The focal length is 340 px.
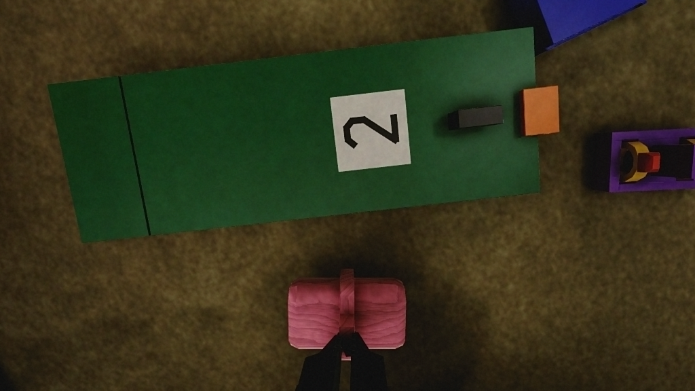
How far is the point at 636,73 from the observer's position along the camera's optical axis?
233 mm

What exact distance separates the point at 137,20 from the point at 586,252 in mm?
359

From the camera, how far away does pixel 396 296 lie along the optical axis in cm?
19.3

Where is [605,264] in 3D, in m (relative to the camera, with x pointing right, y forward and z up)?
(0.192, 0.251, -0.051)

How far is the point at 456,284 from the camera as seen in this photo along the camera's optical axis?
25.3cm

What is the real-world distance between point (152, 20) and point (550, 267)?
0.334m

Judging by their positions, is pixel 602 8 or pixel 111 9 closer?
pixel 602 8

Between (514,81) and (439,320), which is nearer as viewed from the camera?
(514,81)

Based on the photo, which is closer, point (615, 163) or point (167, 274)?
point (615, 163)

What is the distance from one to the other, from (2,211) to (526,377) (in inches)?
16.28

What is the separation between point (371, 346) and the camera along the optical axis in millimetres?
198

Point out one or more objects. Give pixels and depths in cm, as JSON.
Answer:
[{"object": "ruby ring", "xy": [645, 159], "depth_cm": 20.7}, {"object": "long green box", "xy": [307, 125], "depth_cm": 18.3}, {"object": "pink block", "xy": [315, 312], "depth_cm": 19.2}]

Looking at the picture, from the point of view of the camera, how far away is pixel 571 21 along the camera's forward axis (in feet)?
0.651

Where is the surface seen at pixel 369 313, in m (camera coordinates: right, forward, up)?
(0.013, 0.192, -0.068)

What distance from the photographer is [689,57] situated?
232 millimetres

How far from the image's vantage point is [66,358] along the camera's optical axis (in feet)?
0.859

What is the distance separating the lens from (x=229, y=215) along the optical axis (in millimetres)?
189

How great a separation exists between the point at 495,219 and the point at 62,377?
1.165 ft
